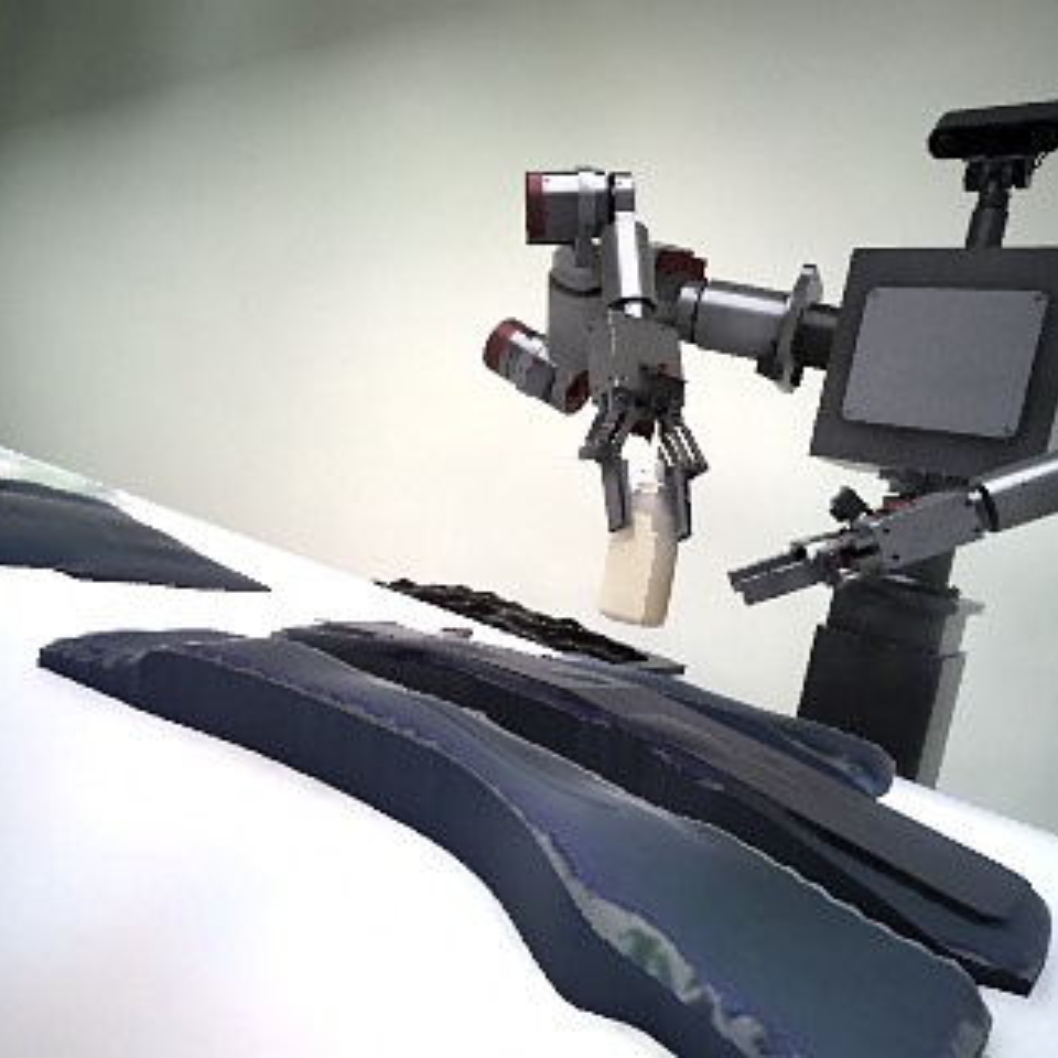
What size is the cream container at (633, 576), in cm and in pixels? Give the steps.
True size ≈ 12.4 cm
Opposite edges: (629, 624), (653, 482)
Apparent size = √((653 − 629)² + (624 − 482)²) = 144 px
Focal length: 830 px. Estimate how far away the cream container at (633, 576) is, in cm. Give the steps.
Depth = focal length × true size / apparent size = 830 × 12.4 / 144 = 71.5 cm
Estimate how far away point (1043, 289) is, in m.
0.96
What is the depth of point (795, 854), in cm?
44.0
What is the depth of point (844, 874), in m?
0.42
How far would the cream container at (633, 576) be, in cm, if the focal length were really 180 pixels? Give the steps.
Depth = focal length × true size / apparent size = 180 × 12.4 / 144 = 15.5 cm
